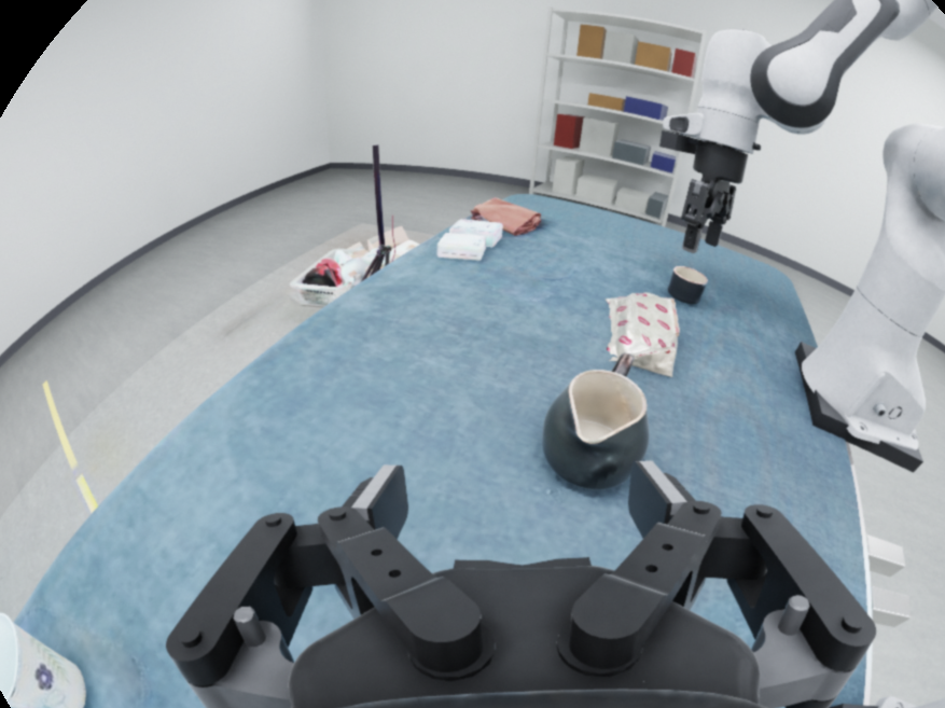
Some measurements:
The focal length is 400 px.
**Question:** width of the black pitcher?
**Answer:** about 8.6 centimetres

**Question:** Could you tell me how far apart the black pitcher at (588, 418) and the rust orange cloth at (518, 214) really are?
**Answer:** about 52.4 centimetres

**Question:** Of the rust orange cloth at (518, 214) and the black pitcher, which one is farther from the camera?
**Answer:** the rust orange cloth

